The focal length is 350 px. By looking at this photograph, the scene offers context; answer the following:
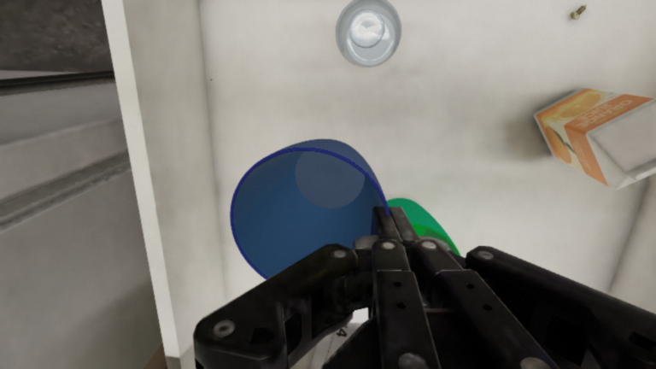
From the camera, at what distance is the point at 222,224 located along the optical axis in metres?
0.346

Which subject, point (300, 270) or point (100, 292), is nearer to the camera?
point (300, 270)

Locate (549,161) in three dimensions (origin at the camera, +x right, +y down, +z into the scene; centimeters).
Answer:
(18.1, -1.9, 28.5)

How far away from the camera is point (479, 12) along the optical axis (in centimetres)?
25.5

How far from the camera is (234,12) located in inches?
10.92

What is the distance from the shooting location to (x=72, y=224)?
0.315 m

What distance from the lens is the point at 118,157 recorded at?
1.250 ft

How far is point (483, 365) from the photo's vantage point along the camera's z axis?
0.080 metres

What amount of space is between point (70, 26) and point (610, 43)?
1.283 metres

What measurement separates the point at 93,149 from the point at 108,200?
0.175 feet

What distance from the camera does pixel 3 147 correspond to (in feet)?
0.837

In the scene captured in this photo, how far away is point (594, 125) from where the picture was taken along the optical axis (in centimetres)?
20.5

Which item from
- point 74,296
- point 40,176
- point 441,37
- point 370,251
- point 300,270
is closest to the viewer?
point 300,270

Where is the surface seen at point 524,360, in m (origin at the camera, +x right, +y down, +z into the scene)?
(0.041, 0.037, 0.073)

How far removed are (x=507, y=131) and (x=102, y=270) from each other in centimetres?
40.3

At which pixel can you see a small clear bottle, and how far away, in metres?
[361, 40], 0.164 metres

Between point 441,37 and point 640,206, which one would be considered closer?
point 441,37

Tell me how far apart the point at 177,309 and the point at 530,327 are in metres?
0.254
